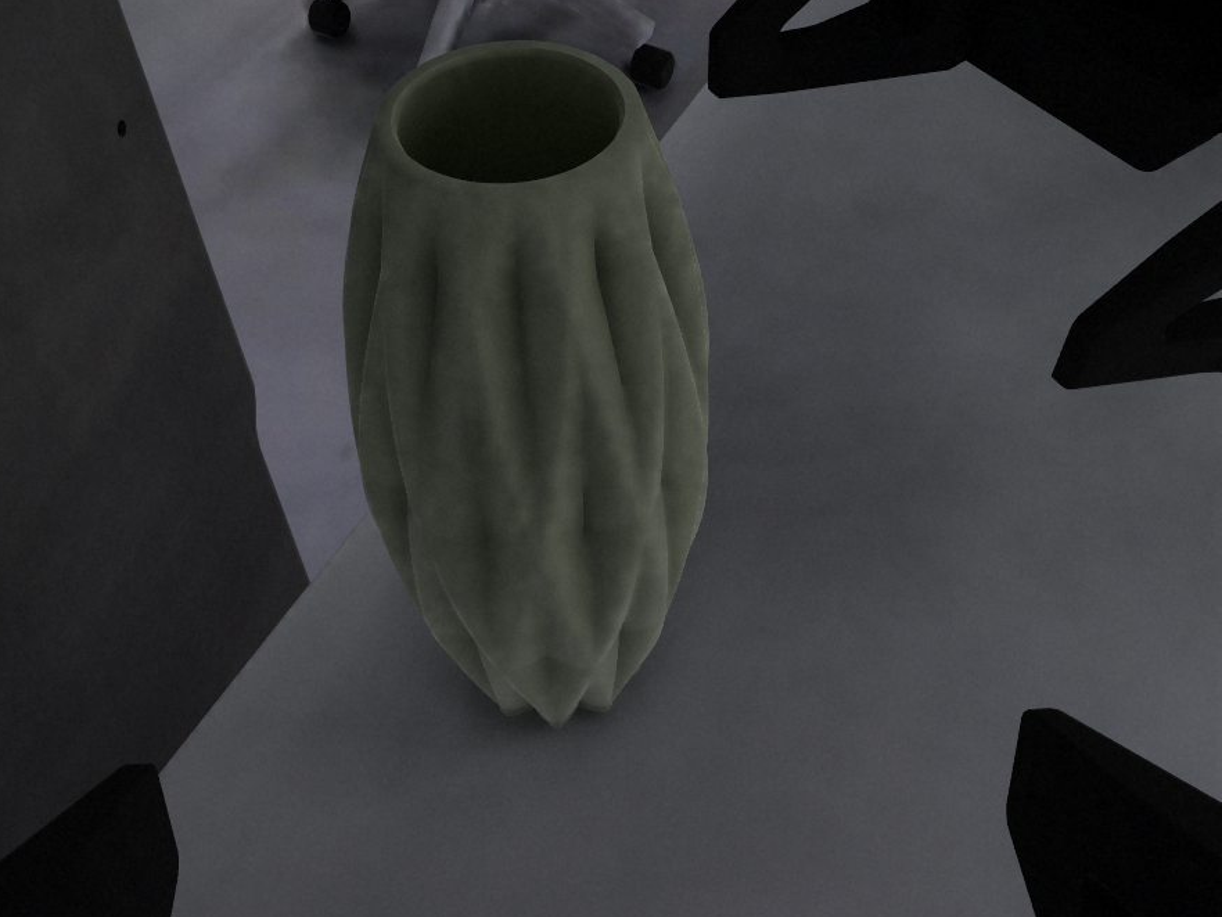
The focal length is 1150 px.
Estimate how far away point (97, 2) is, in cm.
26.6
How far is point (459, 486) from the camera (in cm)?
15.1
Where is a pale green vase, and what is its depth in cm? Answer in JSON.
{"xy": [506, 391], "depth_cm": 14.0}
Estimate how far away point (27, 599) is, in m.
0.264
